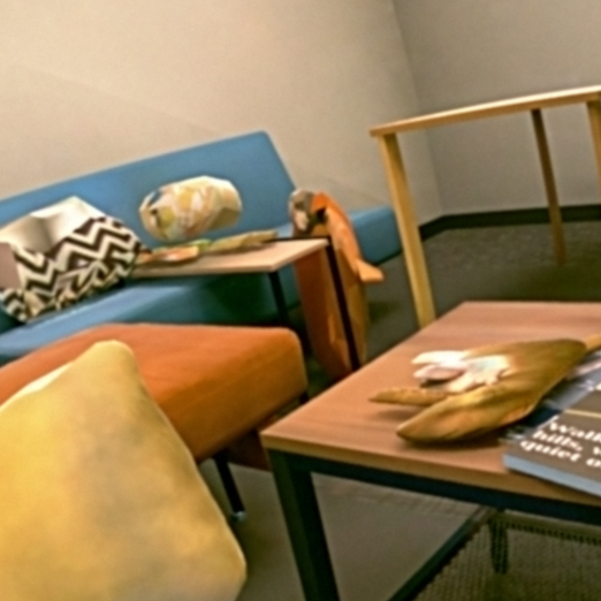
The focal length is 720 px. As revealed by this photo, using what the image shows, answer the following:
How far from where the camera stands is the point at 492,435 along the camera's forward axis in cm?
61.6

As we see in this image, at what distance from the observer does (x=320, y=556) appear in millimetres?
762

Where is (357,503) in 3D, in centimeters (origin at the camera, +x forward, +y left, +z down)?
(148.7, -12.7, 43.1)

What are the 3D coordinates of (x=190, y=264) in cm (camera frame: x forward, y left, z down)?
(212.0, 32.6, -11.0)

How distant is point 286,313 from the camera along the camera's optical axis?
5.853ft

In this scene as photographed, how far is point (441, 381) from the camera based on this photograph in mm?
704

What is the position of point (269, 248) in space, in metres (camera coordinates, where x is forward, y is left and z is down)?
(2.044, 0.086, -0.150)

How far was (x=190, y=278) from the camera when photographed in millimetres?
2206

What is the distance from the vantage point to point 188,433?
44.22 inches

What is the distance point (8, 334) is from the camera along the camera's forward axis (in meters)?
2.029

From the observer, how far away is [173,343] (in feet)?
4.539

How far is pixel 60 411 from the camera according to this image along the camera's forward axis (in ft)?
1.519
